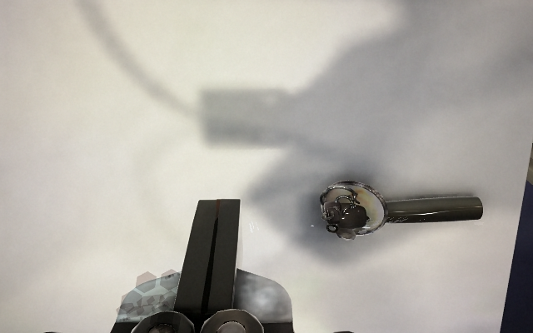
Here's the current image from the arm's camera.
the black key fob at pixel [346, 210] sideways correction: 0.05 m right
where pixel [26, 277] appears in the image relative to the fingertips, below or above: below
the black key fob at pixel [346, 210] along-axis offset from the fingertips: 0.06 m
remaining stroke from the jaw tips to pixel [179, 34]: 0.07 m
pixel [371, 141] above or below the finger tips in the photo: above
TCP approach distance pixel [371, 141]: 0.07 m
